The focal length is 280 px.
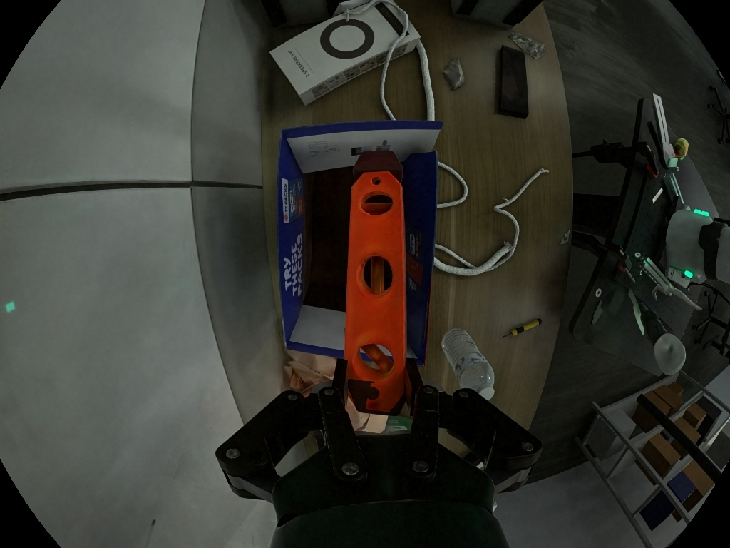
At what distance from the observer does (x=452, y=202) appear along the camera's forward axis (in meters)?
0.478

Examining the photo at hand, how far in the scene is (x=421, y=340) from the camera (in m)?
0.313

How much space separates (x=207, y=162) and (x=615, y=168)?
6.259 ft

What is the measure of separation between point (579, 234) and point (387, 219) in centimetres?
53.0

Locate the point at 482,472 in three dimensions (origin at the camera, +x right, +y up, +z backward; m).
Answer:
(0.046, -0.076, -0.083)

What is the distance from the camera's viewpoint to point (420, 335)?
12.47 inches

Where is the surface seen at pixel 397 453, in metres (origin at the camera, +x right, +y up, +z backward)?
(0.013, -0.072, -0.098)

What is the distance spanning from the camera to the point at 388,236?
199mm

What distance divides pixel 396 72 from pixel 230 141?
317 millimetres

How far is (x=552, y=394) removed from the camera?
1498 millimetres

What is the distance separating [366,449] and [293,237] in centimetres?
24.9

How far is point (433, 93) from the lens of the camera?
0.432 metres

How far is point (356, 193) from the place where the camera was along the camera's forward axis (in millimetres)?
217

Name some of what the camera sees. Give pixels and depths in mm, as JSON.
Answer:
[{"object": "plastic water bottle", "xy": [468, 364], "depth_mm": 426}, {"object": "thin white rope", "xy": [386, 109], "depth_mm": 435}, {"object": "white product box", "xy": [307, 66], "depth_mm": 367}, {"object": "black bar", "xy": [517, 93], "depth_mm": 412}, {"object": "thick white rope", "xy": [462, 272], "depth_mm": 506}]

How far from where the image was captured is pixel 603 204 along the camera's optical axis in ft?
1.764

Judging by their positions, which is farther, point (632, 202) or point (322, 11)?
point (632, 202)

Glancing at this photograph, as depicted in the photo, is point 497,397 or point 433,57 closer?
point 433,57
